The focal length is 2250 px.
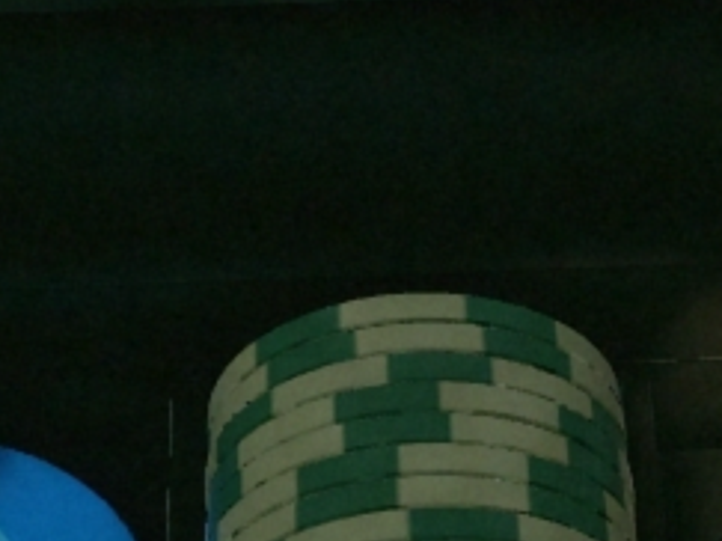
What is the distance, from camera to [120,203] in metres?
0.215

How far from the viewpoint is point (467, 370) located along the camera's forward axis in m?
0.194

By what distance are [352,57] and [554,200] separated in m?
0.027

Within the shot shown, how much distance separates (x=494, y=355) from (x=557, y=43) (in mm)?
44

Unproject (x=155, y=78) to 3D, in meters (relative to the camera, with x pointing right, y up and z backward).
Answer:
(-0.020, 0.019, -0.224)

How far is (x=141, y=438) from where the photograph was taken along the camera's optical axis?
0.229m

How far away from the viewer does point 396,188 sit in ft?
0.706

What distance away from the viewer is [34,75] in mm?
225

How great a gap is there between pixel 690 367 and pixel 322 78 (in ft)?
0.152

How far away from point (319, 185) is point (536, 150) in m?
0.021

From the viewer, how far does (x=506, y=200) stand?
21.5cm

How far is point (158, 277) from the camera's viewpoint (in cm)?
21.0

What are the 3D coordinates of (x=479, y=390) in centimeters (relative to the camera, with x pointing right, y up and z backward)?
(1.0, -1.0, -19.3)

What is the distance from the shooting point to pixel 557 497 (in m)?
0.190

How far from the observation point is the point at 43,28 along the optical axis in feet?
0.763

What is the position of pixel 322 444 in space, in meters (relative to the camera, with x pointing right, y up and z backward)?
(-0.003, -0.015, -0.192)
